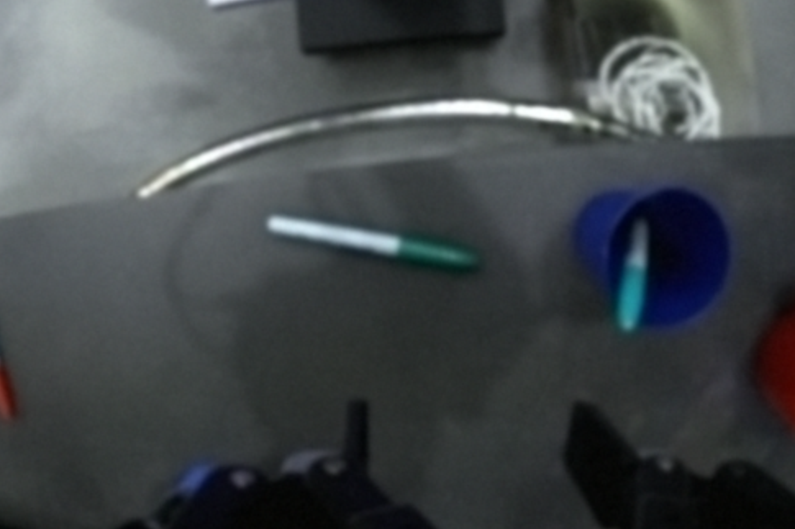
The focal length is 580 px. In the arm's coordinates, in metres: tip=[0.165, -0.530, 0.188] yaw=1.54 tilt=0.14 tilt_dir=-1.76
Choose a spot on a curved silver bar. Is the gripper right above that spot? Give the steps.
Curved silver bar: at (577, 123)
Spot straight below the gripper: (455, 277)
Error right in the picture: about 0.099 m
Error up in the picture: about 0.119 m
Picture right, in the arm's axes = (cos(yaw), sin(yaw)) = (cos(1.54), sin(1.54)) = (0.031, 1.000)
Picture up, in the arm's axes = (-sin(yaw), cos(yaw)) = (-1.000, 0.031)
Move = error right * picture right + error up * picture up = 0.099 * (0.031, 1.000) + 0.119 * (-1.000, 0.031) = (-0.116, 0.103) m
Goal = tip + move = (0.165, -0.530) + (-0.116, 0.103) = (0.049, -0.427) m
Distance to move = sqrt((-0.116)^2 + 0.103^2) = 0.155 m
Lined up (within 0.02 m)? 0.155 >= 0.02, so no
